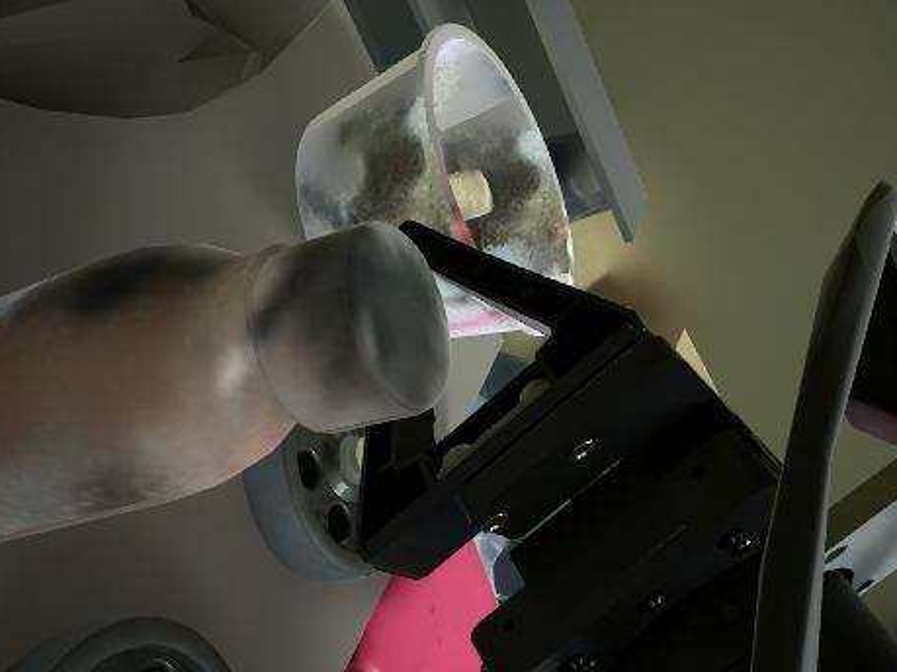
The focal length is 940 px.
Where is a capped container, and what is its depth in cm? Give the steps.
Location: (198, 354)
Edge pixels: (115, 255), (179, 498)
Apparent span = sqrt((179 - 115)**2 + (498 - 255)**2) = 251 px
True span ~ 3.4 cm
Distance from the camera = focal length * true span / apparent span = 940 * 3.4 / 251 = 12.7 cm
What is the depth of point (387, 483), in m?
0.19
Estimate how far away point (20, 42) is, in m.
0.17
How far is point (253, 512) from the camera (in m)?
0.21
